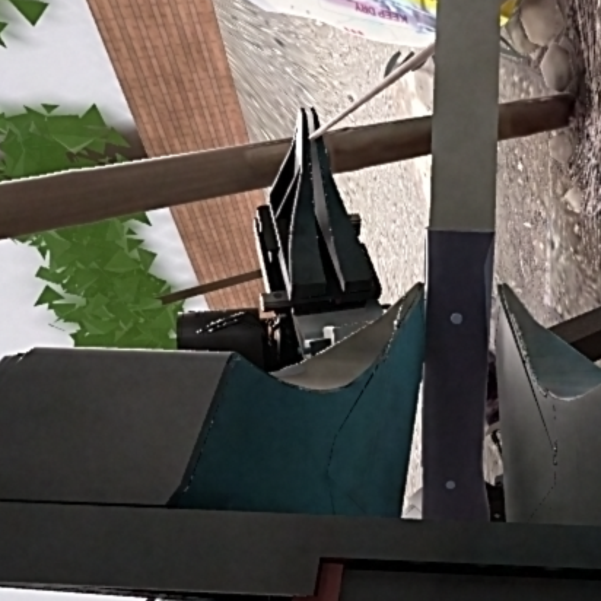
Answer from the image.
Operator: Estimate the distance between the camera and the wooden pole near <69, 206>. In inches, please. Format: JSON
Robot: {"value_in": 30.0}
Operator: what's the real distance the spot at pixel <238, 555> to the wooden pole near <69, 206>
In inches, please. Format: JSON
Robot: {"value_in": 30.8}
Operator: Which of the two, the spot at pixel <238, 555> or the spot at pixel <501, 509>, is further from the camera? Format: JSON
Robot: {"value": "spot at pixel <501, 509>"}
